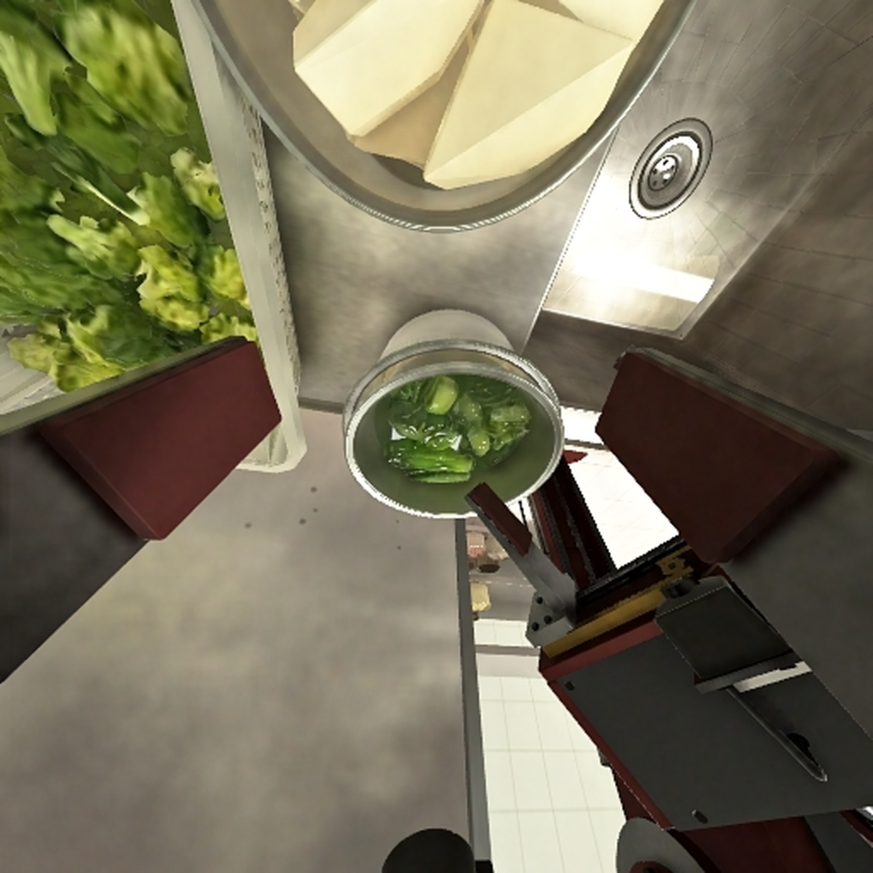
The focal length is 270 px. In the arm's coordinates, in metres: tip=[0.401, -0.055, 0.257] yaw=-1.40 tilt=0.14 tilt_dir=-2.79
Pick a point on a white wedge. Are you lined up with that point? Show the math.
White wedge: at (510, 116)
Where the gripper would land: (439, 254)
Gap right in the image ≈ 0.025 m
Gap up in the image ≈ 0.061 m
Image right, in the arm's axes = (cos(yaw), sin(yaw)) = (cos(-1.40), sin(-1.40)) = (0.170, -0.985)
Image up, in the arm's axes = (-sin(yaw), cos(yaw)) = (0.985, 0.170)
Move = gap right × image right + gap up × image up = 0.025 × (0.170, -0.985) + 0.061 × (0.985, 0.170) = (0.064, -0.014) m
New position = tip + move = (0.401, -0.055) + (0.064, -0.014) = (0.465, -0.069) m
Distance to move = √(0.064² + (-0.014)²) = 0.066 m
Lined up (within 0.02 m)? 0.066 ≥ 0.02, so no
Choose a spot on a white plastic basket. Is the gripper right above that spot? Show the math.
White plastic basket: at (231, 103)
Where the gripper would land: (439, 254)
Gap right in the image ≈ -0.084 m
Gap up in the image ≈ 0.064 m
Image right, in the arm's axes = (cos(yaw), sin(yaw)) = (cos(-1.40), sin(-1.40)) = (0.170, -0.985)
Image up, in the arm's axes = (-sin(yaw), cos(yaw)) = (0.985, 0.170)
Move = gap right × image right + gap up × image up = -0.084 × (0.170, -0.985) + 0.064 × (0.985, 0.170) = (0.049, 0.094) m
New position = tip + move = (0.401, -0.055) + (0.049, 0.094) = (0.450, 0.039) m
Distance to move = √(0.049² + 0.094²) = 0.106 m
Lined up (within 0.02 m)? 0.106 ≥ 0.02, so no
